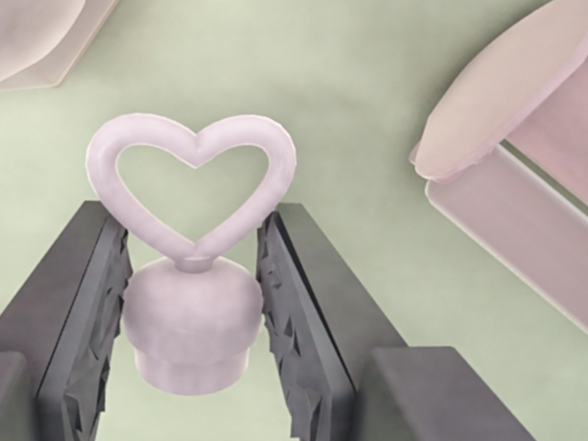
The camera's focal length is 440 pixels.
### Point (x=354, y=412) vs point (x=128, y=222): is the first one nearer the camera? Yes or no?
yes

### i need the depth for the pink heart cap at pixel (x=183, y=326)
~5.7 cm

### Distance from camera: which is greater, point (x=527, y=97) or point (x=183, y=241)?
point (x=527, y=97)

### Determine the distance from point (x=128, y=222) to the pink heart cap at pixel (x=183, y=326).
~1.6 cm

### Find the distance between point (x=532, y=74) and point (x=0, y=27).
~9.6 cm

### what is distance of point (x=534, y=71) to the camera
~8.8 cm

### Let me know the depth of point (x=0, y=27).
~7.1 cm

